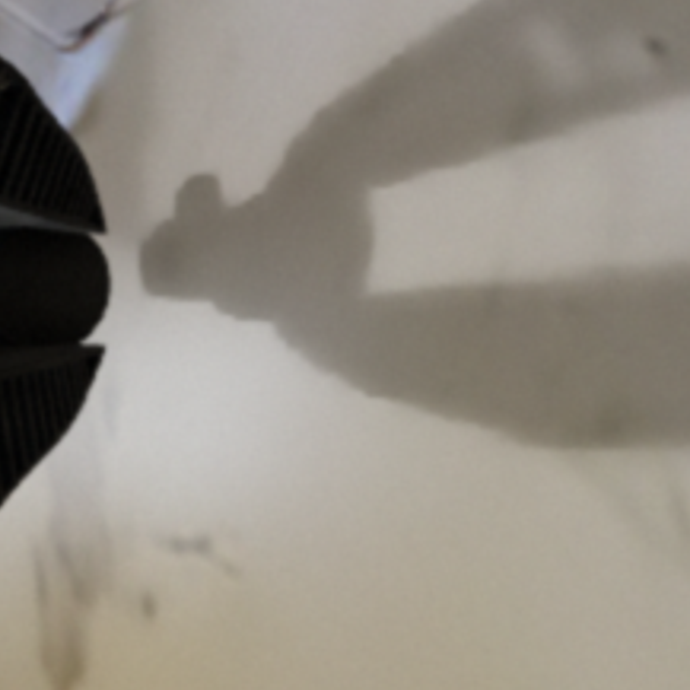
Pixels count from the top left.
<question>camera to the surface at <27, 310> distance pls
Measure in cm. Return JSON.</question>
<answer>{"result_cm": 17.4}</answer>
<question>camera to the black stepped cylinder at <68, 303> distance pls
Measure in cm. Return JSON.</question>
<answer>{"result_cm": 18.1}</answer>
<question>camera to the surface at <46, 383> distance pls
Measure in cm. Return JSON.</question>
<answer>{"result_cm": 16.2}</answer>
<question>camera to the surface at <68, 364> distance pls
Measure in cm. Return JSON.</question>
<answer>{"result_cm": 16.9}</answer>
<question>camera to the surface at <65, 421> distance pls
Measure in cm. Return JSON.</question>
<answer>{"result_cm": 17.0}</answer>
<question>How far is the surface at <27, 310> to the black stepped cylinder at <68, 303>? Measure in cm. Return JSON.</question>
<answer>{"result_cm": 0.9}</answer>
